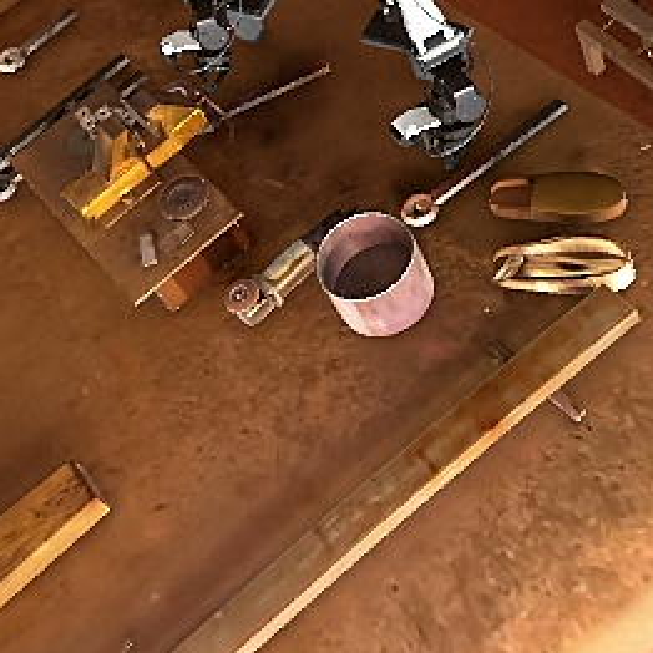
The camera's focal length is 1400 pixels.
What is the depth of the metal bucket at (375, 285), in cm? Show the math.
True size ≈ 22.2 cm
Edge pixels: (346, 219), (402, 331)
Size in the image = √((402 - 346)² + (331 - 219)²) = 125 px
Depth = focal length · true size / size in the image = 1400 · 22.2 / 125 = 248.6 cm
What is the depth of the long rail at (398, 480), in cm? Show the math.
True size ≈ 8.5 cm
Edge pixels: (386, 465), (420, 505)
Size in the image = √((420 - 386)² + (505 - 465)²) = 52 px
Depth = focal length · true size / size in the image = 1400 · 8.5 / 52 = 228.8 cm
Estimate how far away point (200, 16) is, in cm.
265.9
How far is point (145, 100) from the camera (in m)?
2.68
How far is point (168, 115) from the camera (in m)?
2.69
